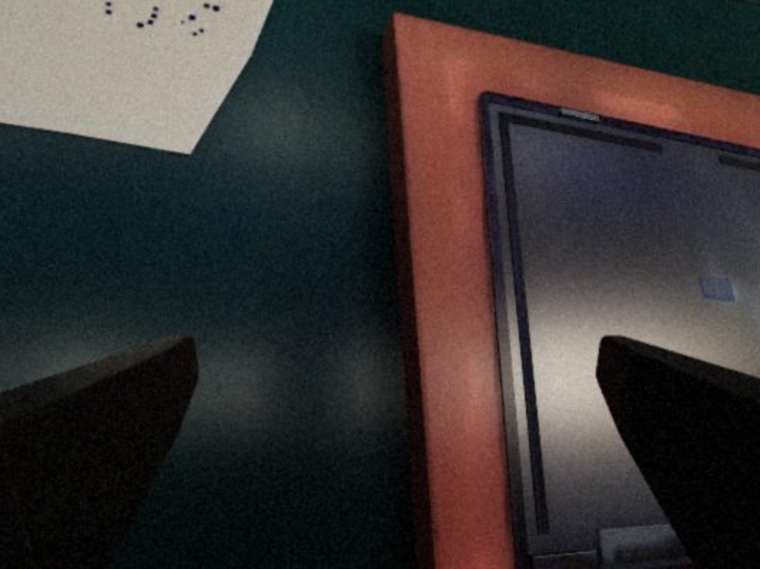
Query: What lateral offset do the fingertips have to make up to be aligned with the orange tray near (437,273)? Tell me briefly.
Result: Laterally, the orange tray near (437,273) lies away from the gripper tips by 2.0 cm right.
Query: Which side would I find the point at (489,2) on relative to my fingers, left or right? Tell me briefly.
Result: To line up with the point at (489,2), the gripper must shift right.
Query: Along the direction of approach, how far does the point at (489,2) lie ahead of the tips? Tell me briefly.
Result: The along-axis distance from the fingertips to the point at (489,2) works out to 25.5 cm.
Query: Work out how far the gripper fingertips are from the point at (381,129). Tell me briefly.
Result: The straight-line distance between the gripper tips and the point at (381,129) is 18.2 cm.
Query: How far apart are the fingertips and the point at (663,77)? Tell me briefly.
Result: Measured at the fingertips, my distance to the point at (663,77) is 30.3 cm.
